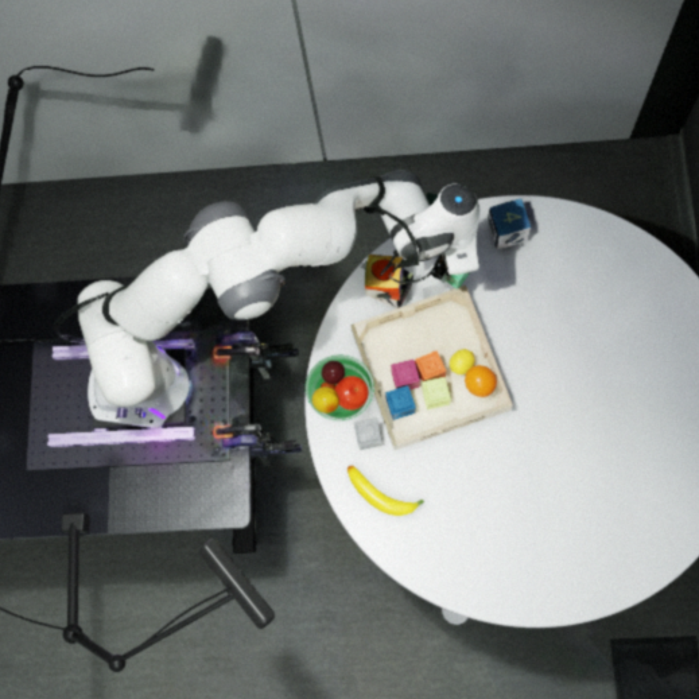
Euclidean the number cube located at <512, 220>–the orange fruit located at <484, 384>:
1.3 feet
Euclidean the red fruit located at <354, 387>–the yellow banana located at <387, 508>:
0.9 feet
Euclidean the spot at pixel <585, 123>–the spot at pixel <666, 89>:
0.9 feet
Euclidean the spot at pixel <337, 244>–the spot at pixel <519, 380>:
2.4 feet
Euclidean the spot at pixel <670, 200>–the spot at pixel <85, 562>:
6.9 feet
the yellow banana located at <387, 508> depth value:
7.5 feet
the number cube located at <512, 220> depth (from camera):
7.9 feet
